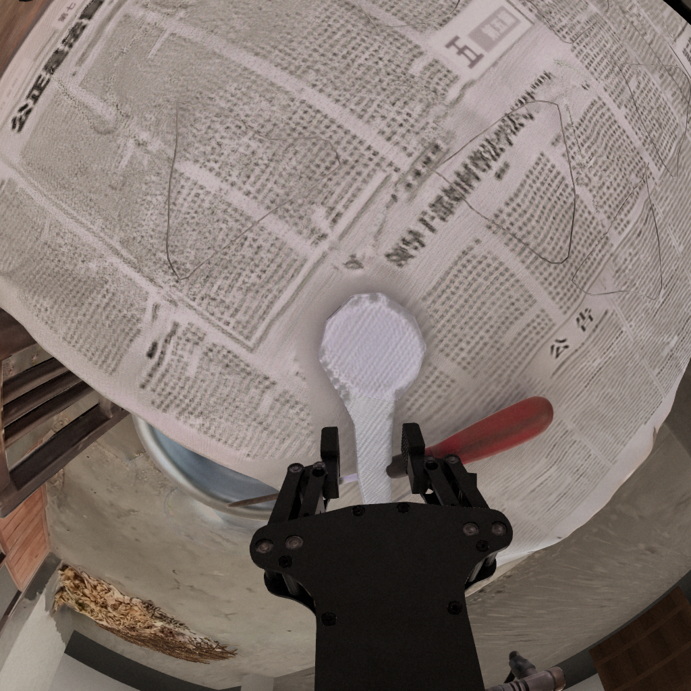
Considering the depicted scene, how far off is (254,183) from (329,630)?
168 millimetres

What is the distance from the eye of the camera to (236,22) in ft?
0.337

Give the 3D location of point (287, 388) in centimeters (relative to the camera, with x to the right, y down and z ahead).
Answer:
(-3.0, 2.2, 17.4)

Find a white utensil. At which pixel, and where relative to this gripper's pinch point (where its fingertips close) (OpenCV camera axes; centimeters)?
[354,354], offset (-0.8, -4.4, -0.5)

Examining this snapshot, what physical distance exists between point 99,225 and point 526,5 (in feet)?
0.840

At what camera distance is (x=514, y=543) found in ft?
0.670

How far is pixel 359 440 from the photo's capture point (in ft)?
0.560

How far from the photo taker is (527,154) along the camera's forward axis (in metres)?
0.129

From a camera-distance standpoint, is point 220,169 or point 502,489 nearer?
point 220,169

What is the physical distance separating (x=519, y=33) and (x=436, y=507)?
0.223 metres

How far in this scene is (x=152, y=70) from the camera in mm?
111

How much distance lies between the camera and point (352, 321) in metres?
0.155

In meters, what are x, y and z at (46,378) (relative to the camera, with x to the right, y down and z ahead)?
(-0.306, 0.033, 0.254)

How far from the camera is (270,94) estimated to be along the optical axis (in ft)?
0.387

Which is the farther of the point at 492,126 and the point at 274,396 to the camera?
the point at 274,396

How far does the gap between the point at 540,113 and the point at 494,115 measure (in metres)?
0.028

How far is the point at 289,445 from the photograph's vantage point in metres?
0.184

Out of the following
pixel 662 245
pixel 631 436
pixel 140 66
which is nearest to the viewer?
pixel 140 66

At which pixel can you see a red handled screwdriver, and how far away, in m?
[507, 436], 0.155 m
